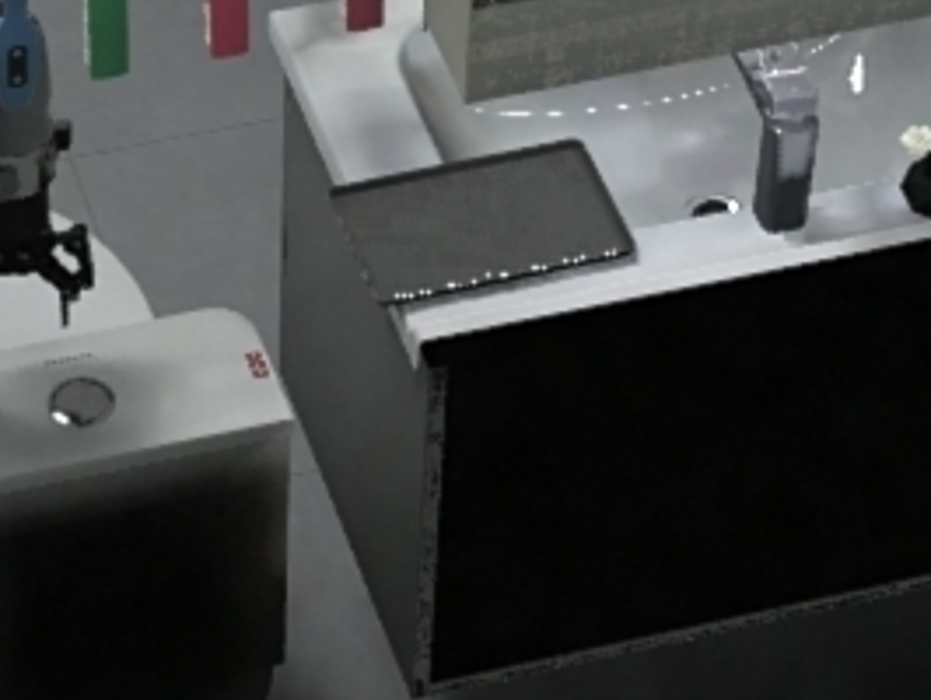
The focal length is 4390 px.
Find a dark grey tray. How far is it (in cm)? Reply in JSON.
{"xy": [460, 232], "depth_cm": 427.8}
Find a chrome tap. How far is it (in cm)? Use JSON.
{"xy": [782, 211], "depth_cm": 426.9}
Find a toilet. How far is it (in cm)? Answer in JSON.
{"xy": [64, 624], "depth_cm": 430.7}
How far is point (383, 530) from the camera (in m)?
4.509
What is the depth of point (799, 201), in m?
4.266
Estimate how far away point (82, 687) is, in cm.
438.0
